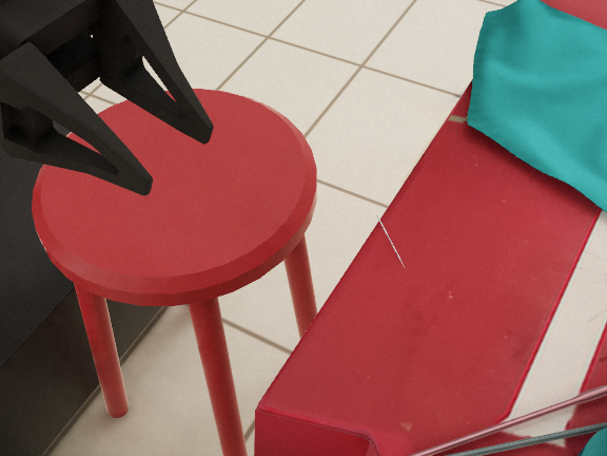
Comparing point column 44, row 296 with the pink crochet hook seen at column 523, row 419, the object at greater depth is point column 44, row 296.
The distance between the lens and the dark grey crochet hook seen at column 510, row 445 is 323 mm.
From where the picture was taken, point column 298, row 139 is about 837 mm away.
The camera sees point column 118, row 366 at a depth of 1026 mm.
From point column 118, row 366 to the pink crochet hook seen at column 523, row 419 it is 783 mm.
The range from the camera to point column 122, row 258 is 734 mm.
